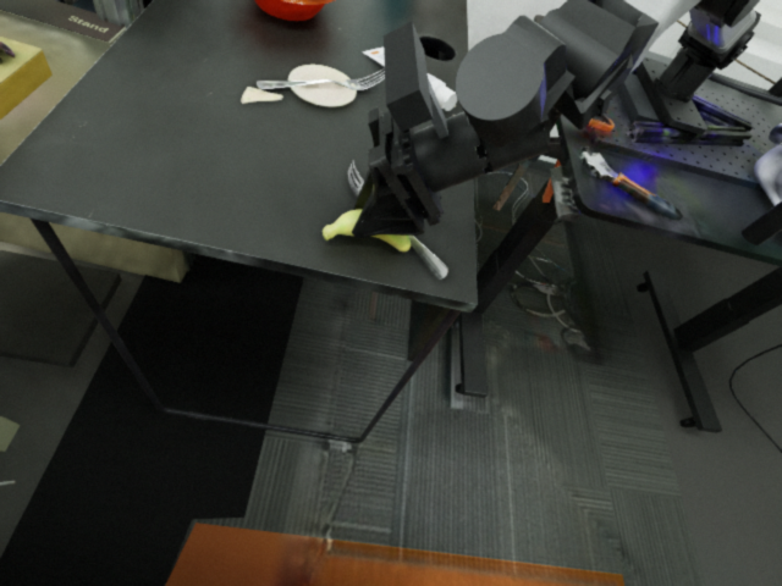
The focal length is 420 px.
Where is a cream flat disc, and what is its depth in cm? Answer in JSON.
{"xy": [346, 95], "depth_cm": 60.4}
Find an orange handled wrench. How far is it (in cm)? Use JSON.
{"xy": [651, 202], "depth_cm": 60.9}
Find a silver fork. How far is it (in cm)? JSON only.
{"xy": [359, 87], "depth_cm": 62.2}
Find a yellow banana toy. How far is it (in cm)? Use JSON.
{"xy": [337, 227], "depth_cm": 44.8}
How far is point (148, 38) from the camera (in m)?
0.573
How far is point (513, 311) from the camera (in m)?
1.435
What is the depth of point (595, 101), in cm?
32.7
